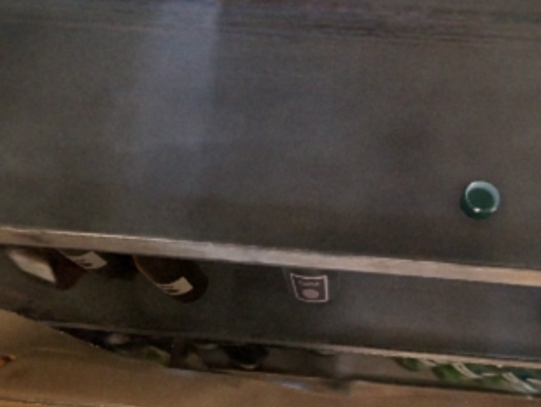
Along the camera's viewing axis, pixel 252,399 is 14 inches out.
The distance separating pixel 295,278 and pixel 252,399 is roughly 7 inches.
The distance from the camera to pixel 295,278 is 20 inches.
